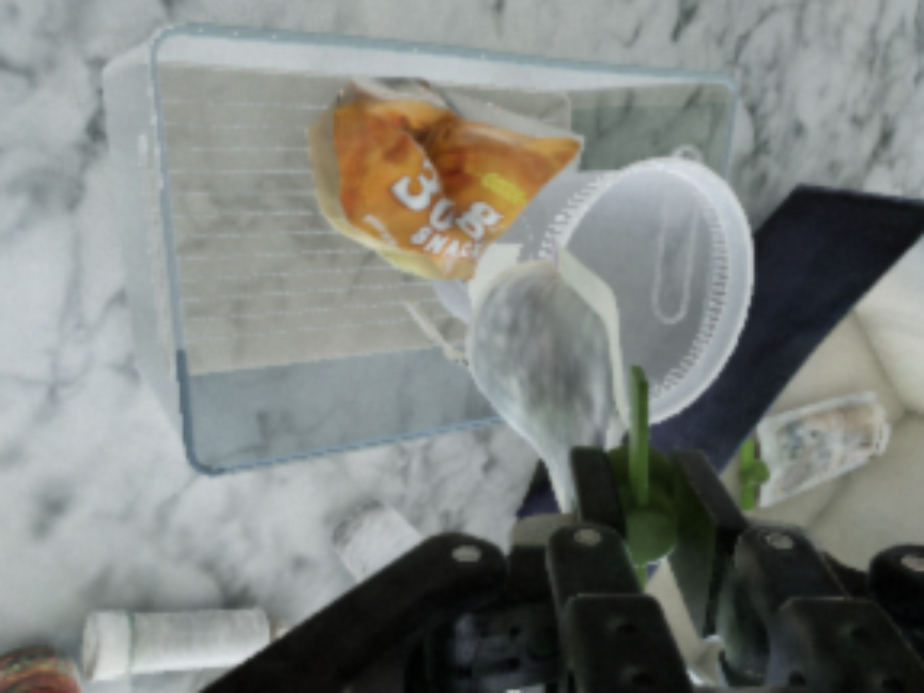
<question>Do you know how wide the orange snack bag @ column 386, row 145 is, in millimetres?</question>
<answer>102</answer>
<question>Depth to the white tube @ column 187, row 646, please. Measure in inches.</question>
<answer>16.6</answer>
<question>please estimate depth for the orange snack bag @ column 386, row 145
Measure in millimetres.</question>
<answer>350</answer>
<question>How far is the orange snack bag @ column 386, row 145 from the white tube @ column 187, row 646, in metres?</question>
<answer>0.268</answer>
